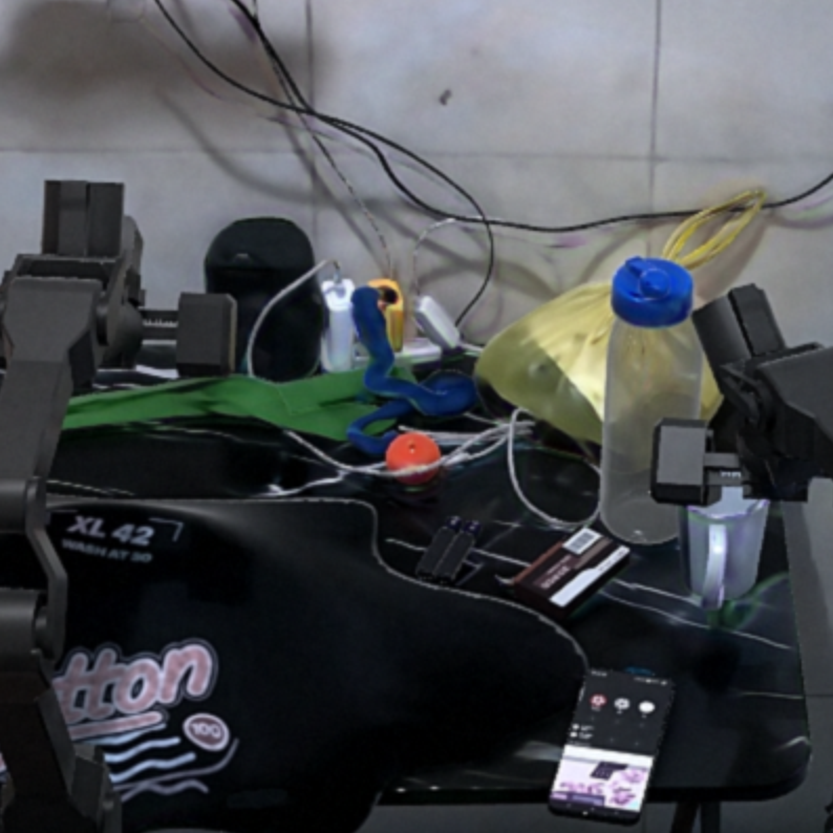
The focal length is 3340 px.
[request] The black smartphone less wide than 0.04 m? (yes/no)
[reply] No.
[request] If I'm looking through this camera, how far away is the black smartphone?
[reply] 2.64 m or so.
